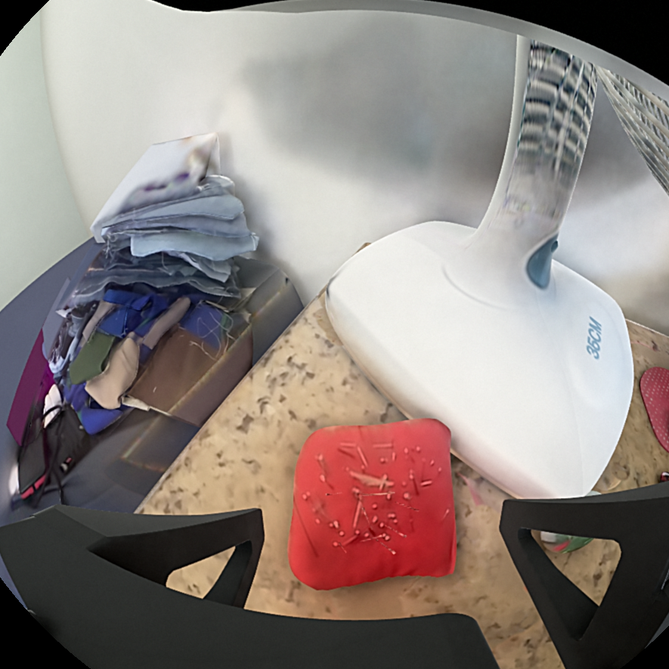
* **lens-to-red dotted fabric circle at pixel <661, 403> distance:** 6 inches
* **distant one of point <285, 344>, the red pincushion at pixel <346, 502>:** point <285, 344>
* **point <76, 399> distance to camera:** 12 inches
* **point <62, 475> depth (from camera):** 10 inches
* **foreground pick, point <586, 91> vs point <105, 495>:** point <586, 91>
